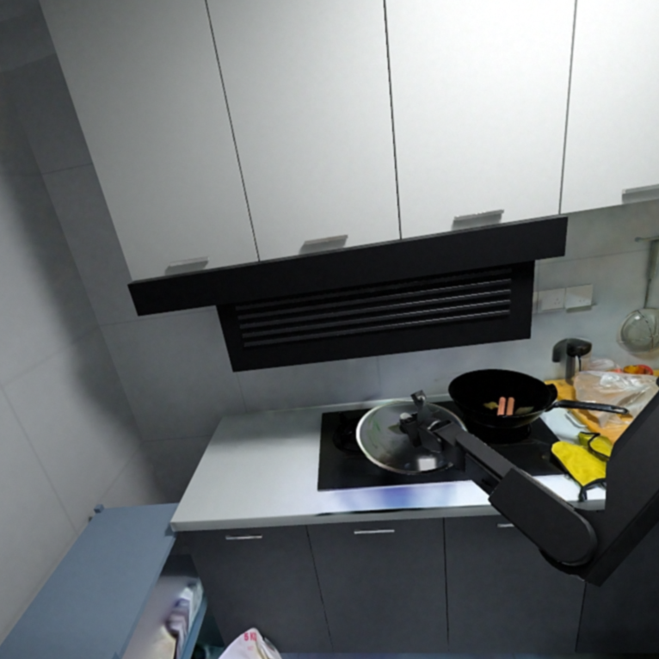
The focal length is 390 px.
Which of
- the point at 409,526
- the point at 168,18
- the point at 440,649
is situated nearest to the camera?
the point at 168,18

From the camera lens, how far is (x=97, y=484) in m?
1.420

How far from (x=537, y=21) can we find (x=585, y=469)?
1.134 m

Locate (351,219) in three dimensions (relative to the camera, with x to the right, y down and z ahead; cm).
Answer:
(5.1, -29.2, 106.0)

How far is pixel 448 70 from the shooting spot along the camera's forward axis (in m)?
0.943

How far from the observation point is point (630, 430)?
67.0 centimetres

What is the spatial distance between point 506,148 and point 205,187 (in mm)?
768

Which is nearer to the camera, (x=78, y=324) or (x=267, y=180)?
(x=267, y=180)

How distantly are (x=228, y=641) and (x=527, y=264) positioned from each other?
1.663 meters

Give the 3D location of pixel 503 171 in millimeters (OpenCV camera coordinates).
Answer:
(426, -390, 1019)

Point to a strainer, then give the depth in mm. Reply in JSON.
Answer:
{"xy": [638, 332], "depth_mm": 1506}

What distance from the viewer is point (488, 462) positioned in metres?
0.798

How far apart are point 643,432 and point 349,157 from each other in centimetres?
82.8

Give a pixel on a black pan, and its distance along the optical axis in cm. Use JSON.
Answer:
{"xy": [464, 390], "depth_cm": 148.2}

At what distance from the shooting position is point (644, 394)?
1312mm

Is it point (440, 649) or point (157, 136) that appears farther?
point (440, 649)

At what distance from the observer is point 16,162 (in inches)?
49.14

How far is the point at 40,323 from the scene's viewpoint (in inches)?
49.23

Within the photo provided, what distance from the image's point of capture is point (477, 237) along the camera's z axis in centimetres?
104.8
